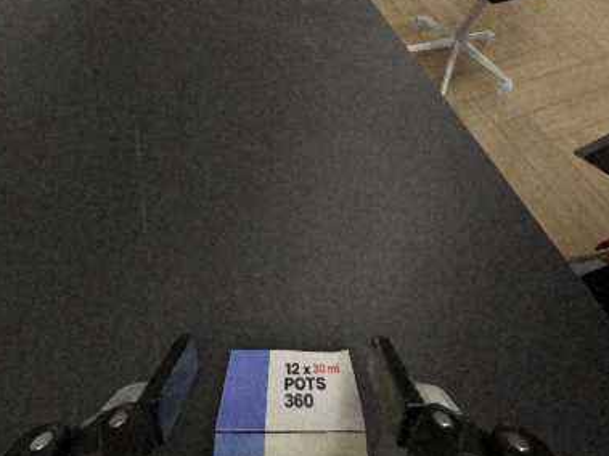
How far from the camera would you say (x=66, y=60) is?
0.852 feet

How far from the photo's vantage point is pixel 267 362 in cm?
13.8

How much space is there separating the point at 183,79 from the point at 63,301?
230 mm

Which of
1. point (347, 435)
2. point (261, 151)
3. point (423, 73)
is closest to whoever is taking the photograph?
point (347, 435)

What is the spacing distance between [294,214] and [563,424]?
0.222 meters

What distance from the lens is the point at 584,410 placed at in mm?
163

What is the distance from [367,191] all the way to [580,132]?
1.761 meters

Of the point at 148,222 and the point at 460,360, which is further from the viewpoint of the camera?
the point at 148,222

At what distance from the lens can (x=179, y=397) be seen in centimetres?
9.3

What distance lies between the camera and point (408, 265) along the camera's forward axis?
0.636ft

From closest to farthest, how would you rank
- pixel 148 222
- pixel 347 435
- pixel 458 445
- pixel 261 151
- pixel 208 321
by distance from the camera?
pixel 458 445, pixel 347 435, pixel 208 321, pixel 148 222, pixel 261 151

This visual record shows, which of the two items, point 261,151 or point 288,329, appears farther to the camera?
point 261,151

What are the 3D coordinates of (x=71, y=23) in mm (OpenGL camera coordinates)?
(-268, 230, -284)

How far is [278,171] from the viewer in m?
0.221

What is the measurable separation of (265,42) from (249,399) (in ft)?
1.107

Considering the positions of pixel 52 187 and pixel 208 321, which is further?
pixel 52 187

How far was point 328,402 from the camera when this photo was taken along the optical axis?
12.2cm

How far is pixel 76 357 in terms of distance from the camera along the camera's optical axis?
0.149m

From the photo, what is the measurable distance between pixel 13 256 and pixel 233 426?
0.212m

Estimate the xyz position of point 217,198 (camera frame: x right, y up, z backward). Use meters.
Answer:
(-0.075, 0.023, -0.206)

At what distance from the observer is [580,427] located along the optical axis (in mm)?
158

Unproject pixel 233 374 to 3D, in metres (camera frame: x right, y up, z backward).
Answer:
(-0.041, -0.083, -0.130)

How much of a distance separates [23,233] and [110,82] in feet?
0.551
